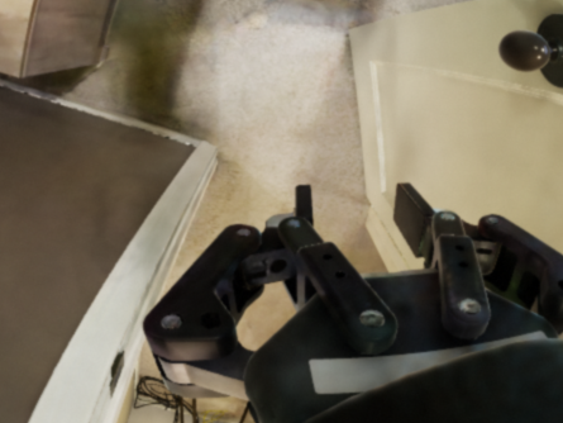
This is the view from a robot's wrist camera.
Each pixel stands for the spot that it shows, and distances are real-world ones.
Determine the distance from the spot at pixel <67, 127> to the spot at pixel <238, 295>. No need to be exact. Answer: About 100 cm.
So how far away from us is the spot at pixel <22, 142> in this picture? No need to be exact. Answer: About 68 cm.
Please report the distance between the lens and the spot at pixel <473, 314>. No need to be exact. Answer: About 7 cm.
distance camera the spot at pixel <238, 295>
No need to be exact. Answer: About 12 cm.
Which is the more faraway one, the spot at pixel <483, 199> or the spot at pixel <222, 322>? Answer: The spot at pixel <483, 199>.
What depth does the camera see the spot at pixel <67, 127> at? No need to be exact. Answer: About 86 cm.
